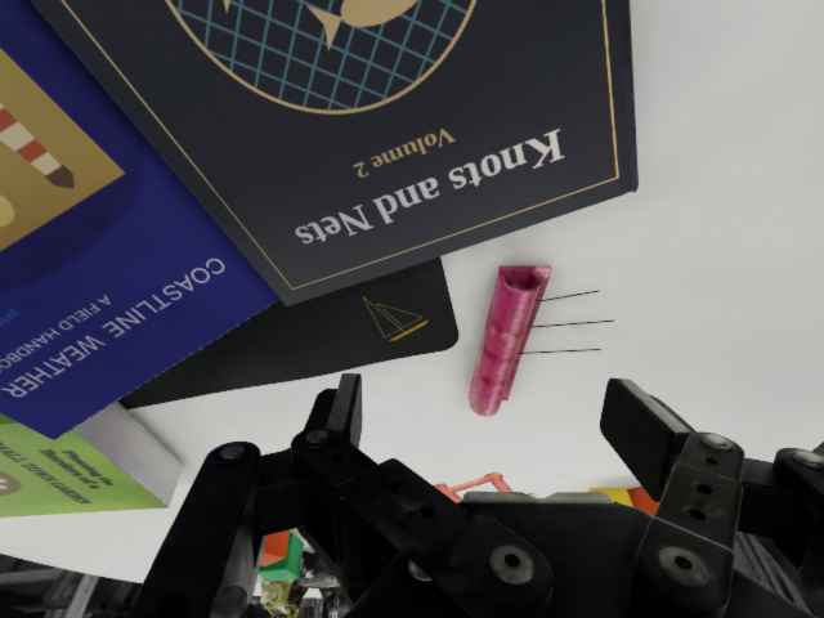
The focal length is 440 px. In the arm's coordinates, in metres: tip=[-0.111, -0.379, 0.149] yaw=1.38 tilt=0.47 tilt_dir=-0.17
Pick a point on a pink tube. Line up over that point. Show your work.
Pink tube: at (504, 334)
Where the gripper would land: (453, 234)
Error right in the picture ~ 0.049 m
Error up in the picture ~ -0.102 m
Picture right, in the arm's axes = (cos(yaw), sin(yaw)) = (cos(1.38), sin(1.38)) = (0.190, 0.982)
Picture up, in the arm's axes = (-sin(yaw), cos(yaw)) = (-0.982, 0.190)
Move = error right * picture right + error up * picture up = 0.049 * (0.190, 0.982) + (-0.102) * (-0.982, 0.190) = (0.109, 0.029) m
Target = tip + move = (-0.111, -0.379) + (0.109, 0.029) = (-0.002, -0.350) m
Length of the move = sqrt(0.109**2 + 0.029**2) = 0.113 m
Lined up before the move (within 0.02 m)? 0.113 >= 0.02, so no
